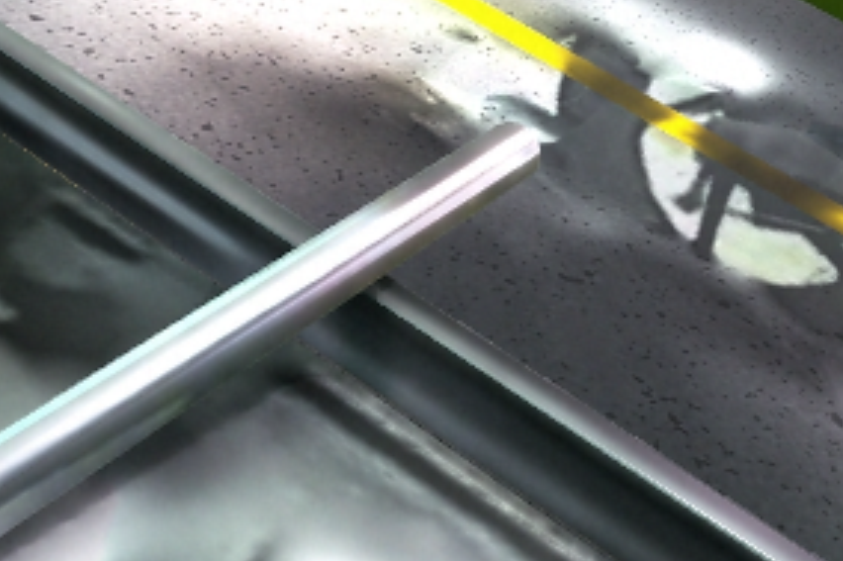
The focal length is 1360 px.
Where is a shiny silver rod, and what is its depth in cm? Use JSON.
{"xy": [13, 485], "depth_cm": 22.2}
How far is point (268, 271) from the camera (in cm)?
27.3
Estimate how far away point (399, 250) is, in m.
0.293
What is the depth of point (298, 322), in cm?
27.1
